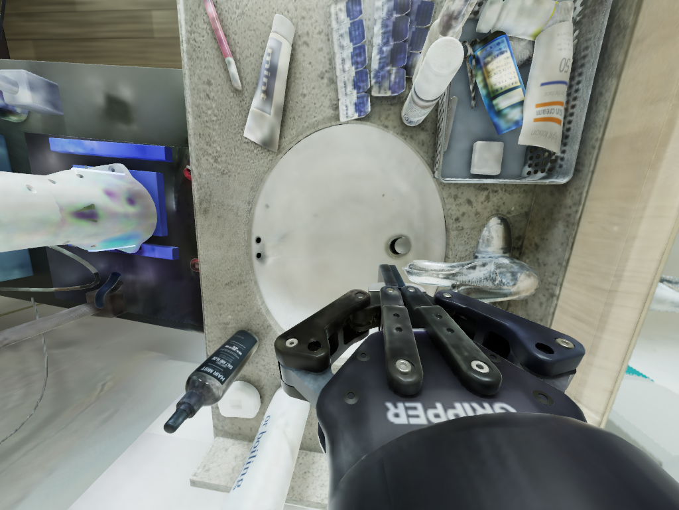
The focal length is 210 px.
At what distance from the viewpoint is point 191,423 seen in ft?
1.712

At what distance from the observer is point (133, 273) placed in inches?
21.09

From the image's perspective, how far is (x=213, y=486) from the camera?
0.400 m

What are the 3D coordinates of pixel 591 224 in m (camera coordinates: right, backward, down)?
(0.277, -0.232, -0.034)

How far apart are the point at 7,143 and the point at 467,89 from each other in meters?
1.025

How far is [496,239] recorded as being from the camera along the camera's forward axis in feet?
1.070

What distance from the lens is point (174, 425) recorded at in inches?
9.74

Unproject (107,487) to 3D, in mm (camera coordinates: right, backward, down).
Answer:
(-438, -398, 437)

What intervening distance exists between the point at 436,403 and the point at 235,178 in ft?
1.310

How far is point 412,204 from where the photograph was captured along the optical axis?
459mm

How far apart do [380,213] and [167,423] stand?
47.7 cm

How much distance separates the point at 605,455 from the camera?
3.3 cm

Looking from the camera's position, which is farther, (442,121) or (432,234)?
(432,234)

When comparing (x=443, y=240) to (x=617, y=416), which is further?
(x=443, y=240)

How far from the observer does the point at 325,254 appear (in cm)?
50.4

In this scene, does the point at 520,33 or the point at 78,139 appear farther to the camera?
the point at 78,139

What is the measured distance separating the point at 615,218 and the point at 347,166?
0.367 m
